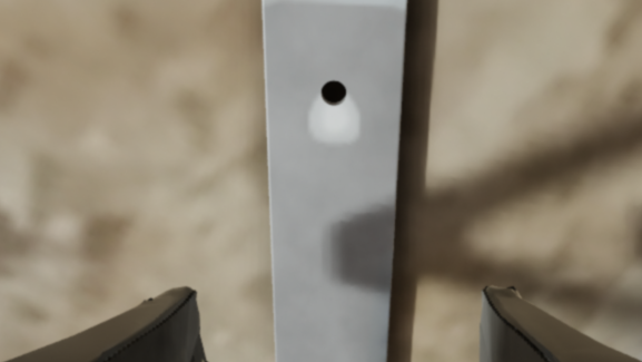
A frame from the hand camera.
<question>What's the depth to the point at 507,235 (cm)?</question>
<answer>13.0 centimeters.</answer>
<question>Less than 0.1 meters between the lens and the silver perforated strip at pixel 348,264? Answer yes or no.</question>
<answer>No.</answer>
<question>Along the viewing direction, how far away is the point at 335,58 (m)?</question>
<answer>0.113 meters.</answer>
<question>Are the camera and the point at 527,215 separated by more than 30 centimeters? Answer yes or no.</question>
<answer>No.</answer>
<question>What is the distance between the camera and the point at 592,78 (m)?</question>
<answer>0.117 meters.</answer>
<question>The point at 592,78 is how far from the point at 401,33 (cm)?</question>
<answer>3.5 centimeters.</answer>
